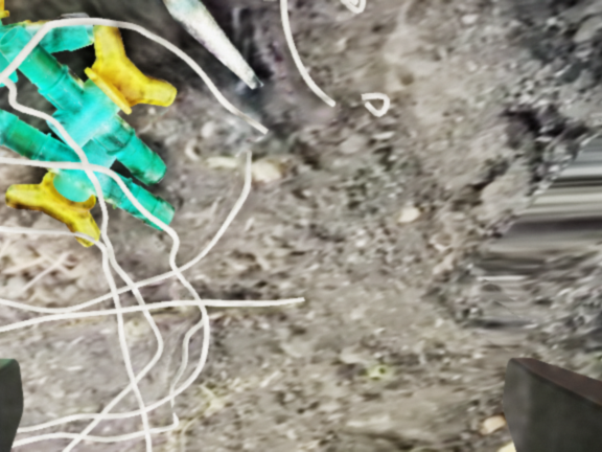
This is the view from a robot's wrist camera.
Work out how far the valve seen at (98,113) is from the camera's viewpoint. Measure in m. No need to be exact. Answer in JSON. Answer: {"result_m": 0.40}
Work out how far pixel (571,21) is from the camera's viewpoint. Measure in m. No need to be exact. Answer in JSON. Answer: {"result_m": 0.37}
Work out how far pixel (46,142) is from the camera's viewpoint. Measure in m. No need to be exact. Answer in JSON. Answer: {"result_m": 0.41}
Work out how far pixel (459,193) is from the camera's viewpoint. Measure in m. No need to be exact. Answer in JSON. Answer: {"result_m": 0.43}
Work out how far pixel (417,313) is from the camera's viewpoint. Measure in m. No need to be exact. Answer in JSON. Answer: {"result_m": 0.47}
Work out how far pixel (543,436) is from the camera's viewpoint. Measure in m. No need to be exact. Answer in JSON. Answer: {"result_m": 0.14}
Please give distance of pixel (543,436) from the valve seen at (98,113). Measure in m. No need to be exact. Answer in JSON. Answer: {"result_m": 0.30}
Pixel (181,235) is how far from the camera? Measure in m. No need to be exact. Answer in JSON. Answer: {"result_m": 0.47}
